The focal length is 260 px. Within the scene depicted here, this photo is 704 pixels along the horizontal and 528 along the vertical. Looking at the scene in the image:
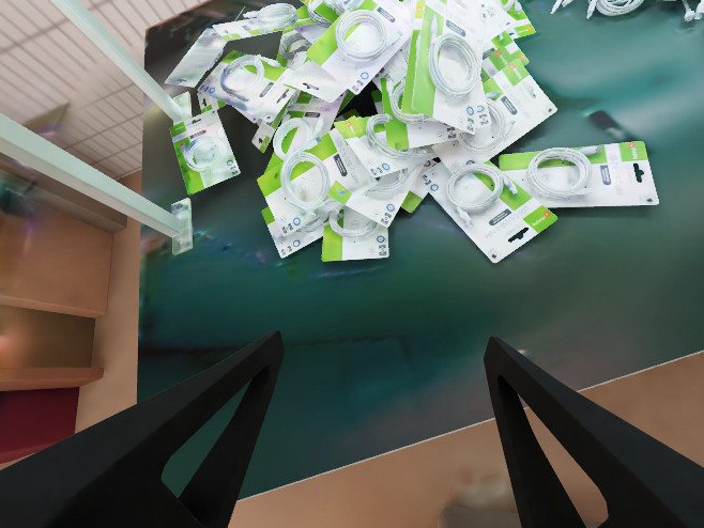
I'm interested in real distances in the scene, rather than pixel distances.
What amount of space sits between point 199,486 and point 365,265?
1.063 ft

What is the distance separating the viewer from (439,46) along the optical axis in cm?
32.4

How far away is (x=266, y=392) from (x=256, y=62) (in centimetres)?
53.2

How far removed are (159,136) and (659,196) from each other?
0.932 metres

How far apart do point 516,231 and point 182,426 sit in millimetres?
394

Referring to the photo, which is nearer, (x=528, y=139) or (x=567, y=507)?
(x=567, y=507)

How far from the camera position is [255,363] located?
9.7cm

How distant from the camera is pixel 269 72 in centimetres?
45.8

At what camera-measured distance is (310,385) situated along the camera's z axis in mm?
352

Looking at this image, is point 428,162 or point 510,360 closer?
point 510,360

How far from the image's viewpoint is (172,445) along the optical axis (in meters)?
0.064

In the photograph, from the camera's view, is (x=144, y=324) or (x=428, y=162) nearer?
(x=428, y=162)

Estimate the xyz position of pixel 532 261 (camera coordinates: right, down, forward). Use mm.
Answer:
(243, -3, 331)

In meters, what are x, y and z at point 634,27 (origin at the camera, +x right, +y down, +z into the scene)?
(0.484, -0.401, 0.421)

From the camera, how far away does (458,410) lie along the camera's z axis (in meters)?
0.293

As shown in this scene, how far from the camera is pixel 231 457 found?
0.090m

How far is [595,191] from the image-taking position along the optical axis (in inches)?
12.93
